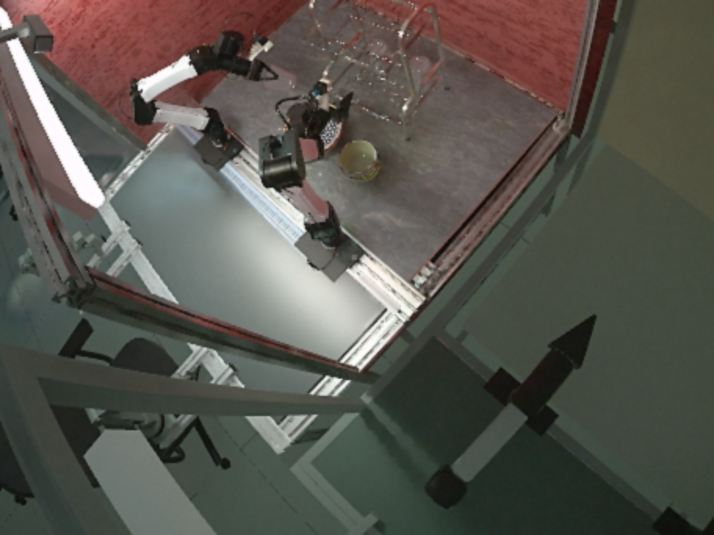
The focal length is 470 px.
Give me the direct distance from the pale green bowl at (357,157) to pixel (102,113). Give it in feet. A rough figure will do. Tell me briefly.
Approximately 3 feet.
Give me the direct distance from the silver dish rack at (417,11) to pixel (400,7). Give it in feet. A rough figure will do. Tell me briefly.
Approximately 2 feet.
Give me the direct distance from pixel (506,57) to pixel (229,122). Give it in feet. A rough figure will do. Tell me briefly.
Approximately 3 feet.
Give me the direct distance from pixel (432,177) to pixel (188,296). Give it in feet. A rough figure will do. Tell me briefly.
Approximately 3 feet.
Of the two, the pale green bowl at (357,157) and the silver dish rack at (417,11), which one is farther back? Tell me briefly.
The more distant is the pale green bowl.
Could you estimate how far pixel (506,57) is from the camera in feet? A rough figure will do. Tell me briefly.
It's roughly 4 feet from the lens.
Need depth of pixel (188,296) from the camera. Give it in feet. A rough figure will do. Tell me briefly.
Estimated at 5 feet.
